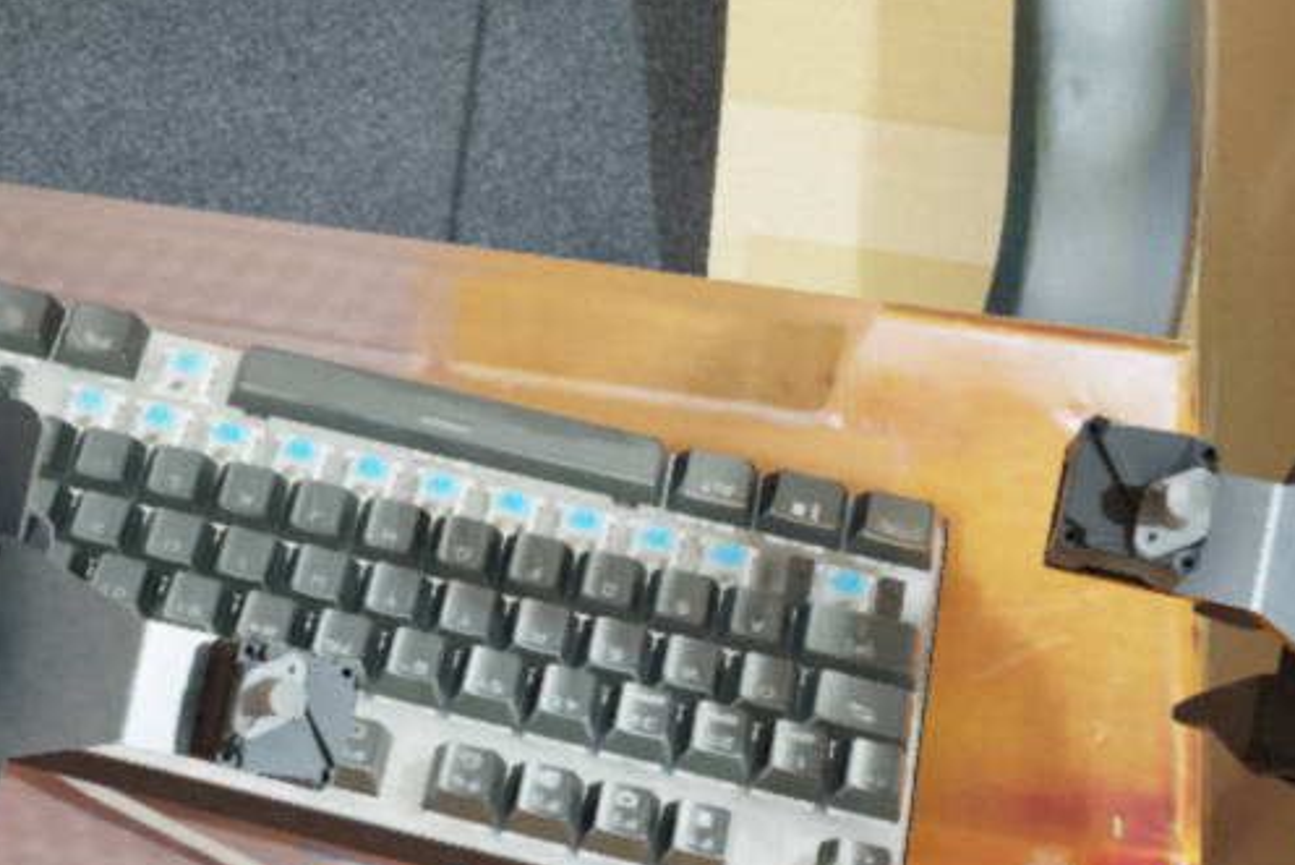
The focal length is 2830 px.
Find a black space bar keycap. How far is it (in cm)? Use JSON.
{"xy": [259, 372], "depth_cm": 75.8}
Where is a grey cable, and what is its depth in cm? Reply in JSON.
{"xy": [244, 863], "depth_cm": 71.5}
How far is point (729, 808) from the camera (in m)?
0.70
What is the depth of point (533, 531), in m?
0.75
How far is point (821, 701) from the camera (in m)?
0.71
